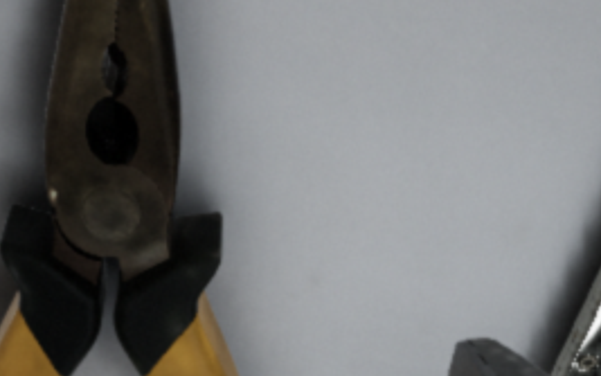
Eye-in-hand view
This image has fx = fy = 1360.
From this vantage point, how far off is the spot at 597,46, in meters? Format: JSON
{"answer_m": 0.209}
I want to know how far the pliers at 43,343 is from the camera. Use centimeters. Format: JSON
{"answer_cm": 21.5}
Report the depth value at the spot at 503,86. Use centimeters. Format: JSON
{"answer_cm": 21.2}
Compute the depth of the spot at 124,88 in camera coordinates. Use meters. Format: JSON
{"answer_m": 0.196}
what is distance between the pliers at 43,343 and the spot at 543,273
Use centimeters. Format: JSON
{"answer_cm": 8.3}
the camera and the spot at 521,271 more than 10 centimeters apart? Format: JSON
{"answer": true}
